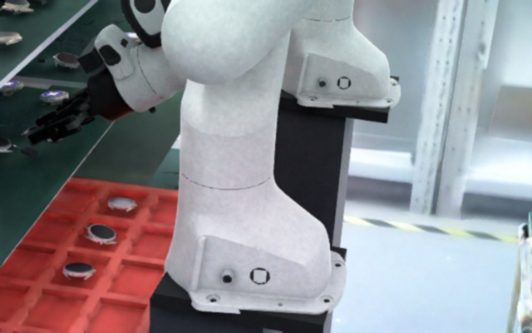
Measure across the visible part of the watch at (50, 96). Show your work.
Physical size ≈ 4.8 cm
Endpoints: (39, 98), (68, 95)
Size in pixels = √((68 - 39)² + (98 - 95)²) = 29 px
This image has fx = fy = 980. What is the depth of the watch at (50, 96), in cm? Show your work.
Distance from the camera = focal length × physical size / size in pixels = 980 × 4.8 / 29 = 162.2 cm
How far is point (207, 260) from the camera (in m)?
1.125
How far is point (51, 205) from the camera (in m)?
1.679
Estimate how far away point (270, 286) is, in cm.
113.5
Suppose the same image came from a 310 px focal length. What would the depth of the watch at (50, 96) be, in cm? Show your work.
Distance from the camera = focal length × physical size / size in pixels = 310 × 4.8 / 29 = 51.3 cm
